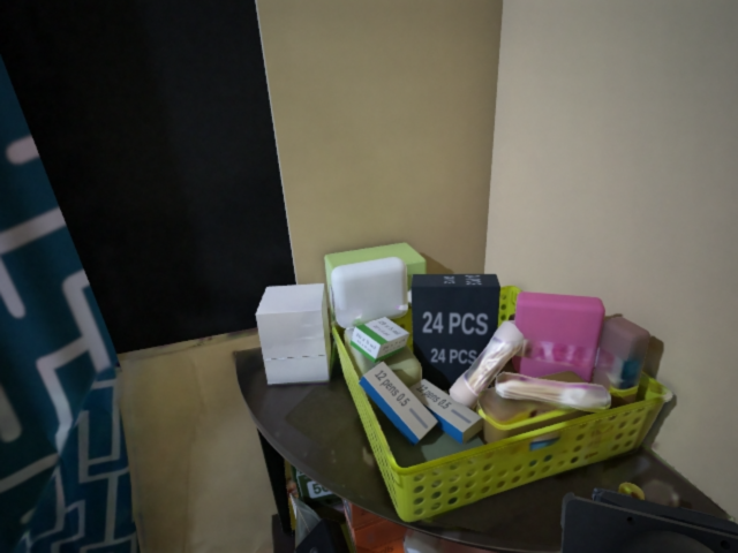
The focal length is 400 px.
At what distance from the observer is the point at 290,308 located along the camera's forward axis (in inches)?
18.59

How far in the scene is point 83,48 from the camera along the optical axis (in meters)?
0.418

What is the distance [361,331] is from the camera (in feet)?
1.311

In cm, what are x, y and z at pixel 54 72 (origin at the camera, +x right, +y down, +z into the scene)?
(-32.6, -21.2, 41.9)

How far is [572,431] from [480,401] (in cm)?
7.7

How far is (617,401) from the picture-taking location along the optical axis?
0.367m

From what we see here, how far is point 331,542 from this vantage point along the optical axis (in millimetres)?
343

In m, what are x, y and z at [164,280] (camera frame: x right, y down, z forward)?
(-0.269, 0.005, 0.532)

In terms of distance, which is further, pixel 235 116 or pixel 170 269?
pixel 170 269

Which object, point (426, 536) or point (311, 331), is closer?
point (426, 536)

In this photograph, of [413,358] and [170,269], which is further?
[170,269]

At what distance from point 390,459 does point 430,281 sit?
0.173 metres

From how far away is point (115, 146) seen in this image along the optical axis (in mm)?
459

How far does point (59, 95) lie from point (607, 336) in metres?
0.598

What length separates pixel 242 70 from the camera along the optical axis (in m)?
0.465

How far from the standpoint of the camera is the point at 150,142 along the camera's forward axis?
467 mm

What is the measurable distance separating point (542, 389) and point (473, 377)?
61 mm
